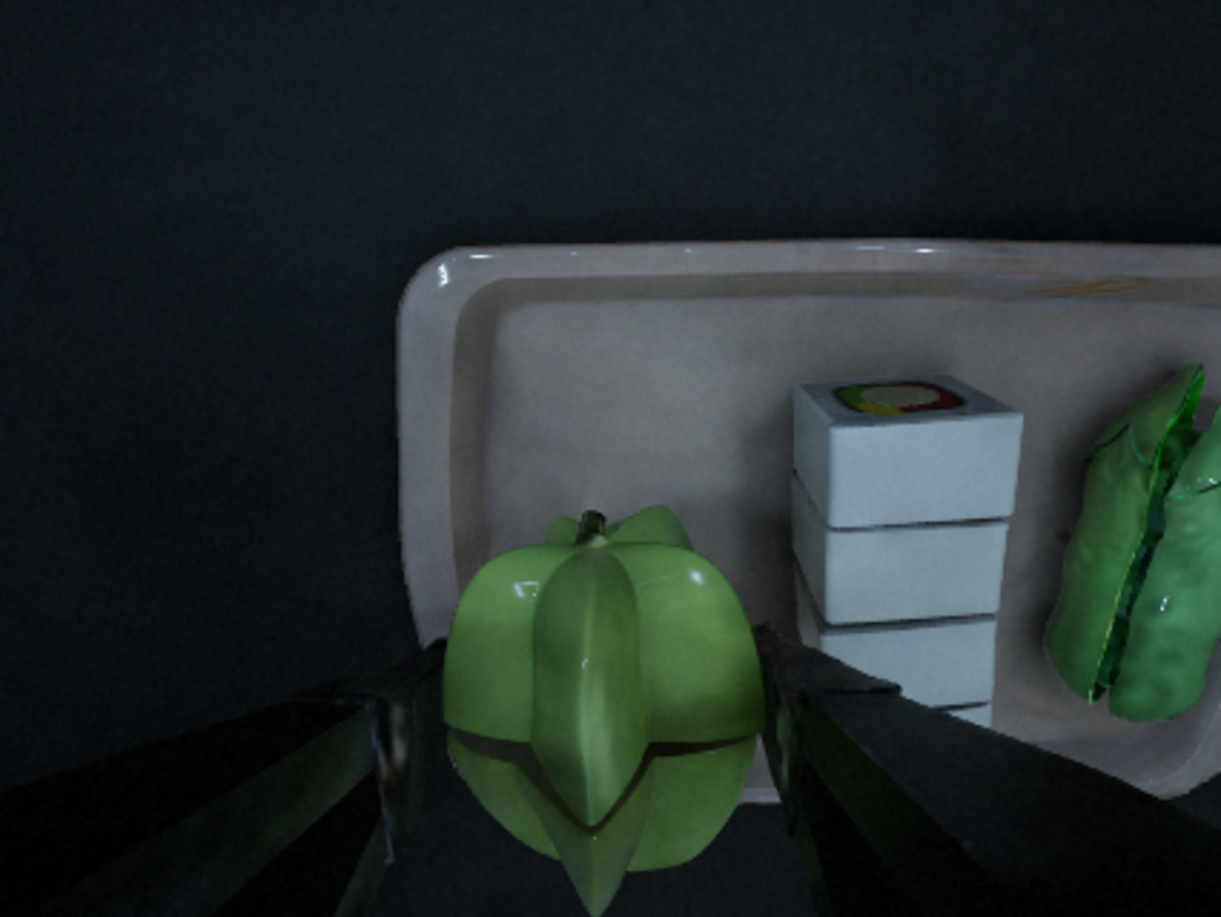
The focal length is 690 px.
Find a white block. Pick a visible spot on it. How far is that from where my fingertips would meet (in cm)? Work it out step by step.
Where the fingertips would meet: pixel (609, 656), depth: about 11.8 cm
White block: pixel (930, 554), depth: about 13.9 cm
Ahead = object depth - fingertip depth = 13.9 - 11.8 = 2.1 cm
Right of the fingertips: about 6.3 cm
Down from the fingertips: about -1.4 cm
Total distance = sqrt(ahead^2 + right^2 + down^2) = sqrt(2.1^2 + 6.3^2 + (-1.4)^2) = 6.8 cm
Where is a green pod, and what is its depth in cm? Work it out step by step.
Location: (1087, 597)
Edges: (1060, 682), (1162, 387)
Span in the image = sqrt((1162 - 1060)^2 + (682 - 387)^2) = 312 px
Actual span: about 7.5 cm
Depth = focal length * actual span / span in the image = 690 * 7.5 / 312 = 16.6 cm
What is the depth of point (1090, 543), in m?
0.162
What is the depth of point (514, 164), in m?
0.151
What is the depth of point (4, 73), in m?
0.144
